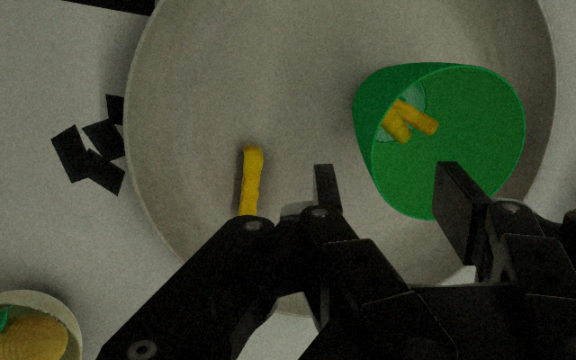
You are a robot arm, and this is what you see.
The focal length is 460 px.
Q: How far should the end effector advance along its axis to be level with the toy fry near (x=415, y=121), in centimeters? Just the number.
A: 10.8
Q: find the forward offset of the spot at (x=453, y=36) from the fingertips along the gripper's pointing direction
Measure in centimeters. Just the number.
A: 13.3
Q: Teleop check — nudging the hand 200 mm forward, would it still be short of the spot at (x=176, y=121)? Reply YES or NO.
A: NO.
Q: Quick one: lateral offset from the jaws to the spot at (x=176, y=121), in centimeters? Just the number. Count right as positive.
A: -10.3
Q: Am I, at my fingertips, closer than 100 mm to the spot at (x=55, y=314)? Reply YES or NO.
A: NO.
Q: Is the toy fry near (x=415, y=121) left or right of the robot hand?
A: right
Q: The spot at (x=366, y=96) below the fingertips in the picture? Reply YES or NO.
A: NO.
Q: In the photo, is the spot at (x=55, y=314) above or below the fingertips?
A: Below.
